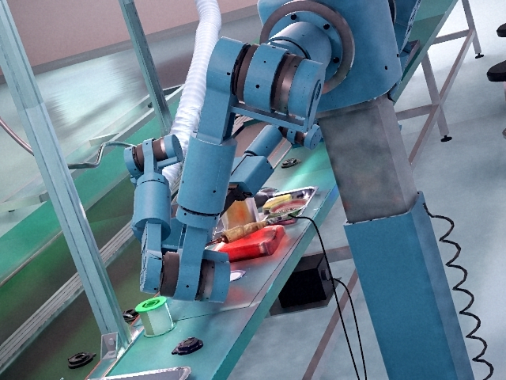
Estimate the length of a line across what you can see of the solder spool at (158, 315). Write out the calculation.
Actual size ≈ 5.6 cm
Edges: (141, 321), (169, 312)
Apparent size = √((169 - 141)² + (321 - 312)²) = 29 px
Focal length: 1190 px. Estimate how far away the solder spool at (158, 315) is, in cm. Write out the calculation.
Distance = focal length × actual size / apparent size = 1190 × 5.6 / 29 = 229.8 cm
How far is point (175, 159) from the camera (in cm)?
223.7
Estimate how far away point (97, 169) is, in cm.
414.9
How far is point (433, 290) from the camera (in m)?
2.35
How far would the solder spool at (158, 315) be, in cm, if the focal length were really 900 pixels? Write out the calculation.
Distance = focal length × actual size / apparent size = 900 × 5.6 / 29 = 173.8 cm
